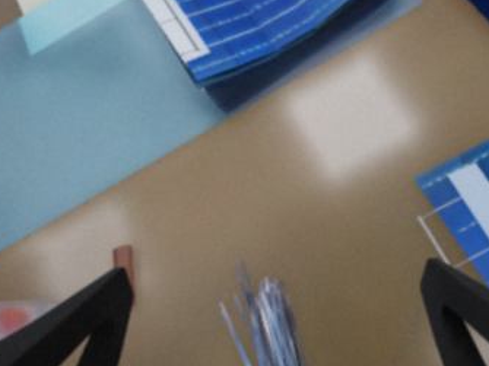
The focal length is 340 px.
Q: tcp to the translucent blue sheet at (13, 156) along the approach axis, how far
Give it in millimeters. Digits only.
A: 208
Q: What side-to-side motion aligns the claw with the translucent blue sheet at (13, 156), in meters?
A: left 0.235
